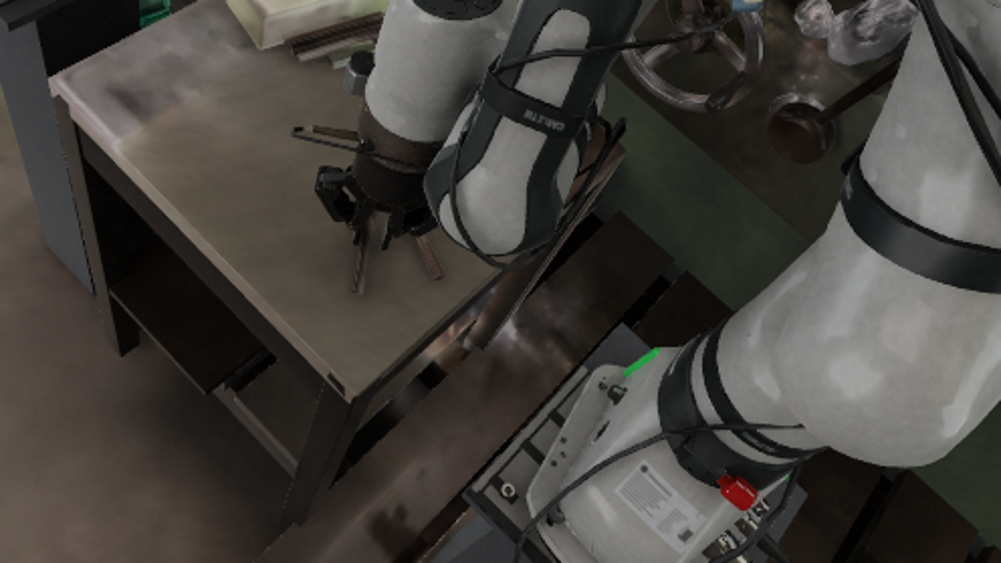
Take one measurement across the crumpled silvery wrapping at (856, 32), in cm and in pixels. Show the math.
Actual size ≈ 6.4 cm
Endpoints: (855, 8), (858, 62)
Size in the image = sqrt((858 - 855)^2 + (62 - 8)^2) = 54 px
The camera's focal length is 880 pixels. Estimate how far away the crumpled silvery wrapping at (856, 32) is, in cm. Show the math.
Depth = focal length * actual size / size in the image = 880 * 6.4 / 54 = 104.3 cm
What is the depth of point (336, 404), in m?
0.893
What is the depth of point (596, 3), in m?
0.471
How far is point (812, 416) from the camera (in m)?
0.455
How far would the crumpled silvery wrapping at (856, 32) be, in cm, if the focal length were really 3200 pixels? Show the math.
Depth = focal length * actual size / size in the image = 3200 * 6.4 / 54 = 379.3 cm
